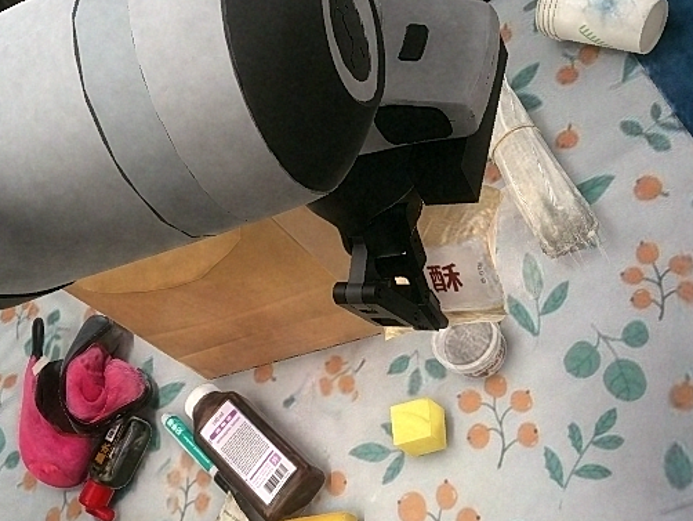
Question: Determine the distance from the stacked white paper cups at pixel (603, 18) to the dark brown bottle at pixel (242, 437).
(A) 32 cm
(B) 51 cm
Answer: (B)

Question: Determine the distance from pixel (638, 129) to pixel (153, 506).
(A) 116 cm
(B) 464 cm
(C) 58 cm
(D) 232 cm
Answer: (C)

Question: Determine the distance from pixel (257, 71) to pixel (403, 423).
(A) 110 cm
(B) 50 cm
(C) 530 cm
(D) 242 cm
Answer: (B)

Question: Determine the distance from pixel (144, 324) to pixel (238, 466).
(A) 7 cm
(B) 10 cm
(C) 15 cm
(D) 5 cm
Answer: (C)

